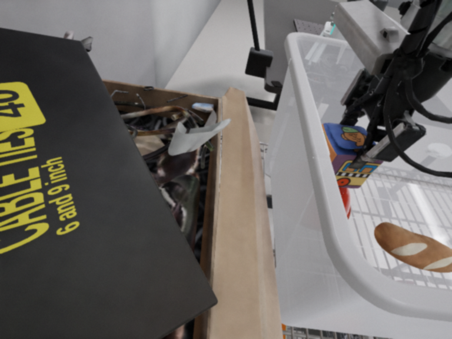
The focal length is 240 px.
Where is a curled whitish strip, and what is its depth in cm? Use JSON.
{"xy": [183, 143], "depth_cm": 18.5}
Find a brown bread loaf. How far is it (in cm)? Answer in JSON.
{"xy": [440, 253], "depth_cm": 38.3}
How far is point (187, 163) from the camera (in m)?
0.28
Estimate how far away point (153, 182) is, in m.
0.16
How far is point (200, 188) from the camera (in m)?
0.26
